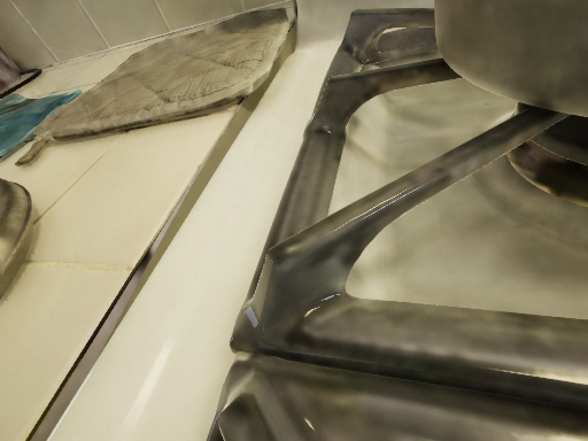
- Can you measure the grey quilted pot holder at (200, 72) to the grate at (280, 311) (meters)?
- Looks like 0.187 m.
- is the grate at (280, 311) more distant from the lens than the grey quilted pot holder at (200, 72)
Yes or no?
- no
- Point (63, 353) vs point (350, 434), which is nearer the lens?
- Point (350, 434) is in front.
